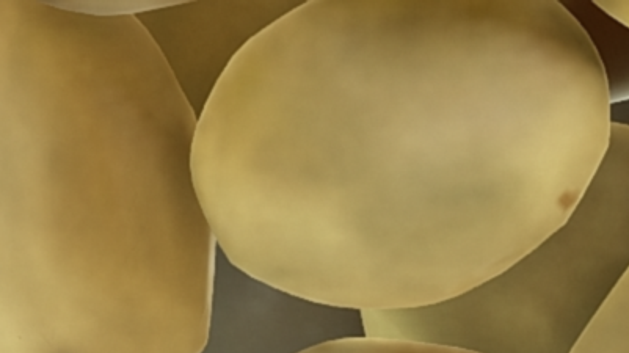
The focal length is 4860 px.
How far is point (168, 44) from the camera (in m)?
0.63
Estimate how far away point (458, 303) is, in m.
0.61
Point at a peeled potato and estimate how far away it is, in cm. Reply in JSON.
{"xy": [505, 113], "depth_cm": 57.5}
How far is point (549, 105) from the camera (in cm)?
57.6
